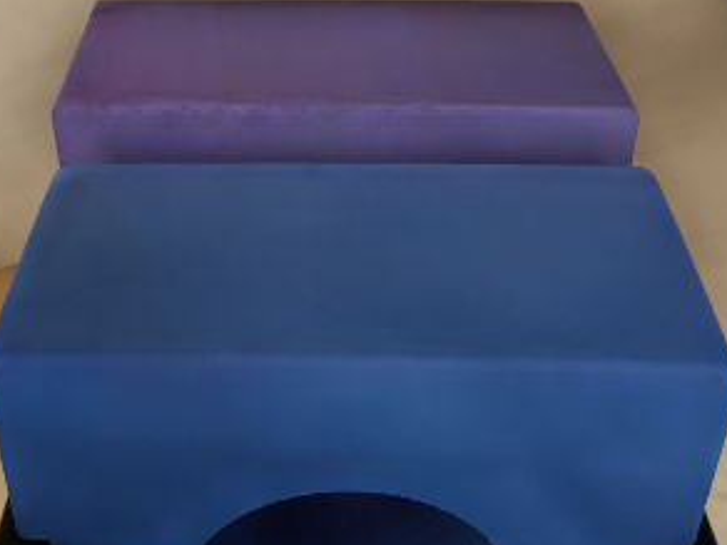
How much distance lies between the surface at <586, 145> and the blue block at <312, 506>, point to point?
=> 2.6 inches.
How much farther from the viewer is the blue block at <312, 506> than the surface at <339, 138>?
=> 0.9 inches.
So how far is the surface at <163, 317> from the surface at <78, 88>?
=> 1.9 inches.
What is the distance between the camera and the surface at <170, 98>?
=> 5.7 inches.
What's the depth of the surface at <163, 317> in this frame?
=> 4.4 inches.
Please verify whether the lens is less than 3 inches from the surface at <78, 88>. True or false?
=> False.
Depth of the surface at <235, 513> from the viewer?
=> 4.7 inches.
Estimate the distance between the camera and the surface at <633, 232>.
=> 5.0 inches.
